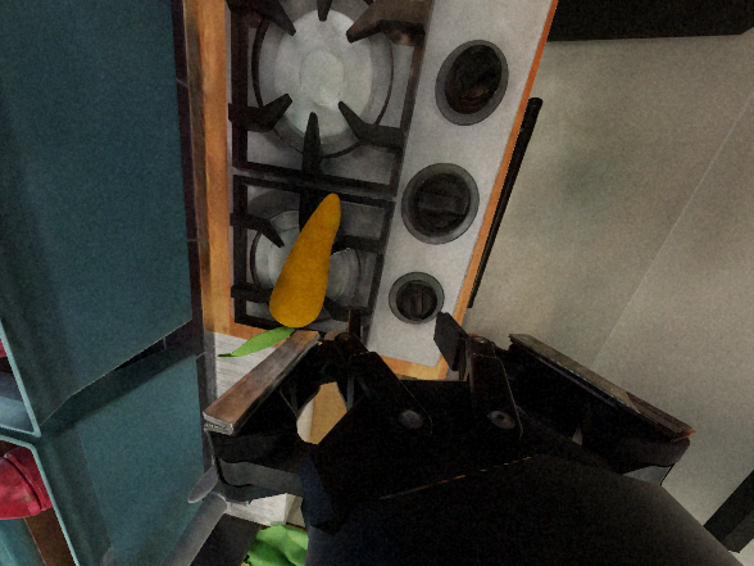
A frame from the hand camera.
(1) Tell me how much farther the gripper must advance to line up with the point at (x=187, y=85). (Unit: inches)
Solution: 4.6
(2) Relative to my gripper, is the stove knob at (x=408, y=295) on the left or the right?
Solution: right
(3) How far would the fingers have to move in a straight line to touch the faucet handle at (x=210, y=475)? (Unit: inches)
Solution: 9.5
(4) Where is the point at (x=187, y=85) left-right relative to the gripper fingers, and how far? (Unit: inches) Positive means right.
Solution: -6.7
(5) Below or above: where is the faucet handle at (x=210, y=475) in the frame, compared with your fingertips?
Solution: below
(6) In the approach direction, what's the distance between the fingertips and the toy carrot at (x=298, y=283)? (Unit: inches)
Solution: 0.9
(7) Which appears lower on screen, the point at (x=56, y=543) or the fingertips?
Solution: the point at (x=56, y=543)
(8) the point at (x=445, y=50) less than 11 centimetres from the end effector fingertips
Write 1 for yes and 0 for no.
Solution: 0
